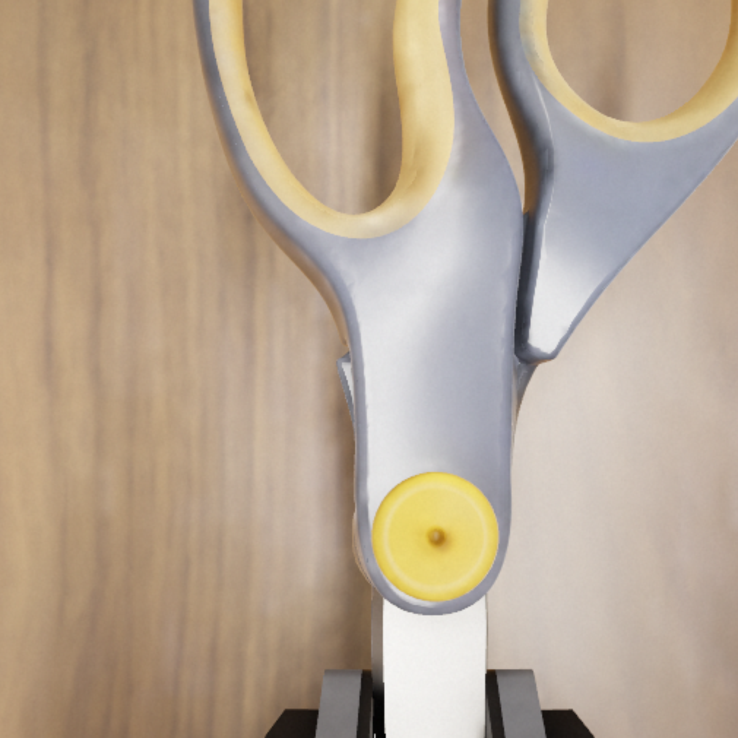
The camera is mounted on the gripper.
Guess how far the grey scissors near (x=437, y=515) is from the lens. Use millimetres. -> 134 mm
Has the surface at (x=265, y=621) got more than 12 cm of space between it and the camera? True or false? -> true
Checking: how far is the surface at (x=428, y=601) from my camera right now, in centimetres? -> 13.3 cm
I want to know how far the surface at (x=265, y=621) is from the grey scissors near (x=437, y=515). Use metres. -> 0.104 m
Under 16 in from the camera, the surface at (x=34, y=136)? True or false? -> true
